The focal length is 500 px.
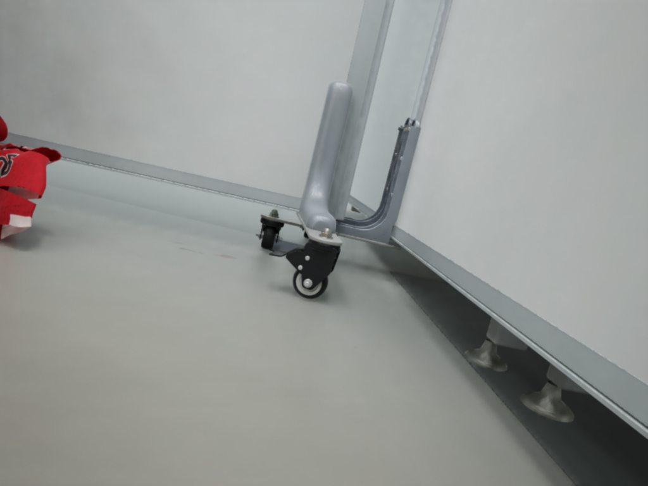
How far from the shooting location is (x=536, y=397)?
39.3cm

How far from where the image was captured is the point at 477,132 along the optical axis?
50.0 cm

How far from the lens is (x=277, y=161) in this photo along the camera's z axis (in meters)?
0.70

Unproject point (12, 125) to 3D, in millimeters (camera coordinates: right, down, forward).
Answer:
(-413, -156, 669)

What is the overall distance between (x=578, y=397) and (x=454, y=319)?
0.611 ft

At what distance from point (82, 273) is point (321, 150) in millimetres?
347

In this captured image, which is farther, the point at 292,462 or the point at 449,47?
the point at 449,47

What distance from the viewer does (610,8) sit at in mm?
316

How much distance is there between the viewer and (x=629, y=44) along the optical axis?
289 millimetres

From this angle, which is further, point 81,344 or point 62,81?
point 62,81

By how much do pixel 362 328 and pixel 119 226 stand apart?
378 millimetres

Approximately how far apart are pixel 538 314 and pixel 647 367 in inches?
3.82

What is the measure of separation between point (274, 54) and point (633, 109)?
502 millimetres

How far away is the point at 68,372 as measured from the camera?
28.1 centimetres

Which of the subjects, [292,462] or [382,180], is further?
[382,180]

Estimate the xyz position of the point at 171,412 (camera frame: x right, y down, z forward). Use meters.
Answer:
(-0.080, 0.089, 0.266)

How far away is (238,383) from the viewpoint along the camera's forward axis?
12.48 inches

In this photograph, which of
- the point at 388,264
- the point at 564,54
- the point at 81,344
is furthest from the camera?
the point at 388,264

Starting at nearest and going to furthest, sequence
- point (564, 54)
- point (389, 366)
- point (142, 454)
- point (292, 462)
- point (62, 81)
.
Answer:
point (142, 454)
point (292, 462)
point (564, 54)
point (389, 366)
point (62, 81)

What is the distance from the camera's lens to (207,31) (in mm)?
669

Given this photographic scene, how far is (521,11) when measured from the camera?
45.8 centimetres

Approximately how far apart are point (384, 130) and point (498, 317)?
727 millimetres

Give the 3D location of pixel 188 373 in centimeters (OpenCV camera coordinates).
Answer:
(-8.4, 8.1, 31.3)
